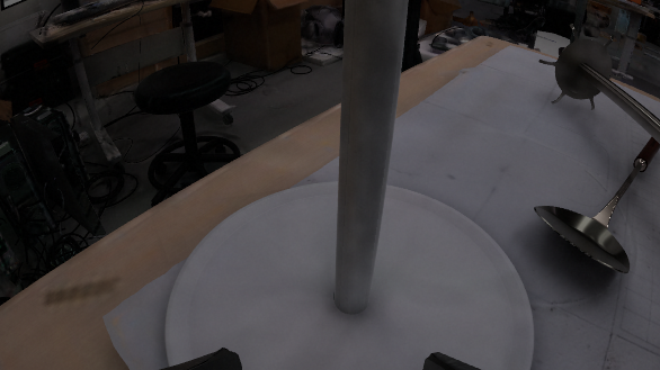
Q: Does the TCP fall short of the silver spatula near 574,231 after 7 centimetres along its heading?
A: yes
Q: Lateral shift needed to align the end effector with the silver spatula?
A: right: 18.4 centimetres
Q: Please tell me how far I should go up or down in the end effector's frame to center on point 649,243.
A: down: 5.4 centimetres
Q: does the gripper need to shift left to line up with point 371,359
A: no
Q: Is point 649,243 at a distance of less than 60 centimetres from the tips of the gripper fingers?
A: yes
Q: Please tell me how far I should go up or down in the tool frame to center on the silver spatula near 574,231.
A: down: 4.5 centimetres
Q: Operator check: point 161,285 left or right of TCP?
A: left
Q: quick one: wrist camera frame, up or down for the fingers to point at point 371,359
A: down
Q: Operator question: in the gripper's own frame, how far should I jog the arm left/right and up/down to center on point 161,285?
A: left: 11.0 centimetres and down: 5.3 centimetres
